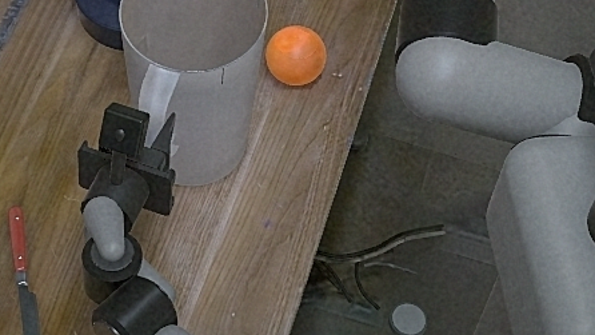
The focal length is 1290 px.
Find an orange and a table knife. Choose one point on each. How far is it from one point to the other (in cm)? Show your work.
Orange: at (303, 46), depth ≈ 160.5 cm
Table knife: at (19, 239), depth ≈ 149.1 cm
Difference in the image plane ≈ 40.0 cm
Depth difference = 160.5 − 149.1 = 11.4 cm
Straight-line distance = √(difference in the image plane² + depth difference²) = √(40.0² + 11.4²) = 41.6 cm
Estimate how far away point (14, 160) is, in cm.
157.1
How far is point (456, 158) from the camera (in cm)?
261.4
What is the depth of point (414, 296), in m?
2.417
